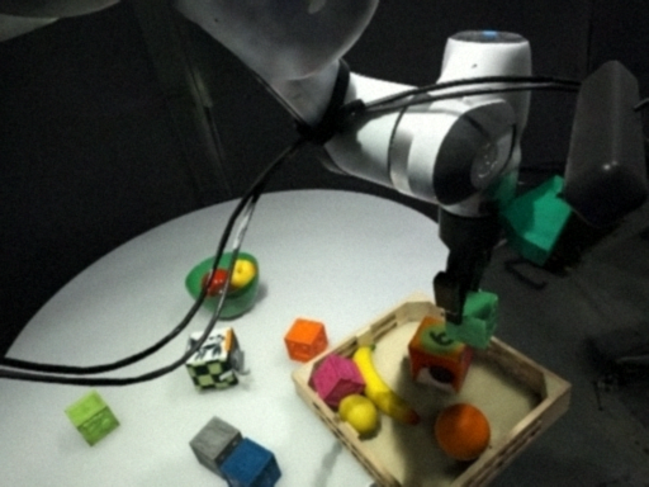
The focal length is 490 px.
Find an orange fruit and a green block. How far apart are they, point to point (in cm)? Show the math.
Orange fruit: at (464, 438), depth ≈ 63.4 cm
Green block: at (472, 331), depth ≈ 64.8 cm
Offset across the image ≈ 13.5 cm
Depth offset = 64.8 - 63.4 = 1.4 cm
Total distance = sqrt(offset across the image^2 + depth offset^2) = sqrt(13.5^2 + 1.4^2) = 13.6 cm
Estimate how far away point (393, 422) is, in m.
0.74
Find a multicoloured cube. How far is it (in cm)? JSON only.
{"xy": [441, 354], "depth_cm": 72.7}
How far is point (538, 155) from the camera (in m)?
2.10
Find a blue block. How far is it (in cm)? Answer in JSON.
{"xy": [260, 463], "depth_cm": 67.1}
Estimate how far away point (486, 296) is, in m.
0.66
